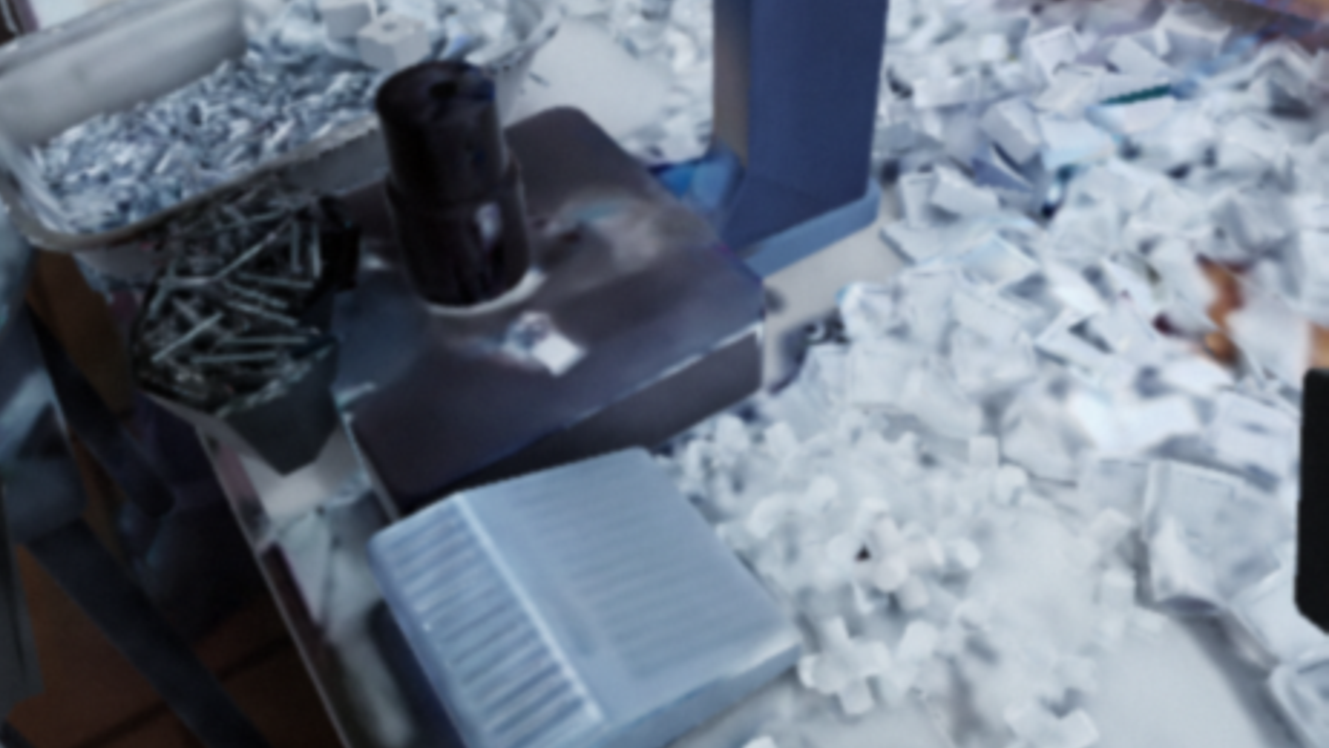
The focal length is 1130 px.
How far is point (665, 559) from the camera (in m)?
0.268
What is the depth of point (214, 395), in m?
0.282
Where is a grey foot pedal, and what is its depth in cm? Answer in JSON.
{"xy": [504, 617], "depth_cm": 24.7}
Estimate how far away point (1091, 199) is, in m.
0.354
